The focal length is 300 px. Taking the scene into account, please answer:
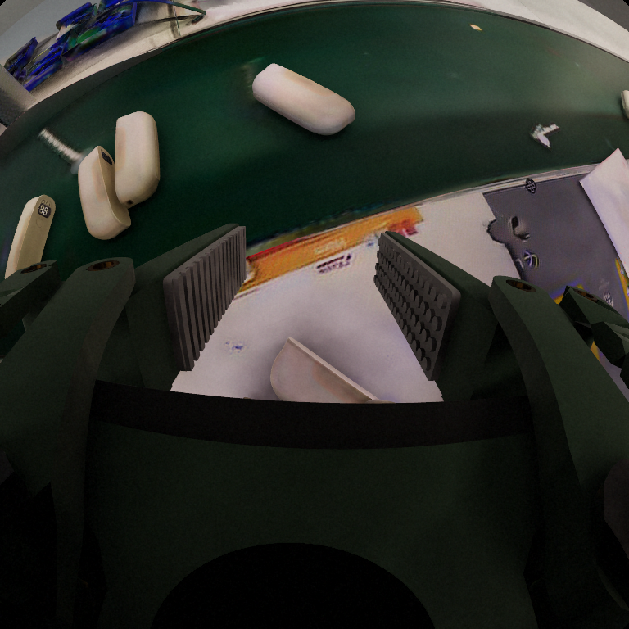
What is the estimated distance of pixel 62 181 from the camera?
9.82 inches

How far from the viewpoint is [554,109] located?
0.272m

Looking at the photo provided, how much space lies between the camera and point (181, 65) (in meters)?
0.266

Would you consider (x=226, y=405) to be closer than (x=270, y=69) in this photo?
Yes

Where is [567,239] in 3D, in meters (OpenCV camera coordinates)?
(0.276, -0.082, 0.243)

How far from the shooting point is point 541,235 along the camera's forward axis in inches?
9.54

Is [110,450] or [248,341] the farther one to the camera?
[248,341]

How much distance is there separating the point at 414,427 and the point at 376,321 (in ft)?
0.697

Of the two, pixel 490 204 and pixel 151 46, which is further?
pixel 151 46

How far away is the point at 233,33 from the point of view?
0.897 feet

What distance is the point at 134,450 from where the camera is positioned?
1.7cm

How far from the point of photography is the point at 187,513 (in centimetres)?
1.4

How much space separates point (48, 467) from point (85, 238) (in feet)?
1.087

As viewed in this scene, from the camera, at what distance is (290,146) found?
0.253 m

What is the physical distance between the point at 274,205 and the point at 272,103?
10.5 cm

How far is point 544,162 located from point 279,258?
33.5 centimetres

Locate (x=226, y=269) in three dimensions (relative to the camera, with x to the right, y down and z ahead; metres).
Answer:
(-0.027, -0.014, 0.090)
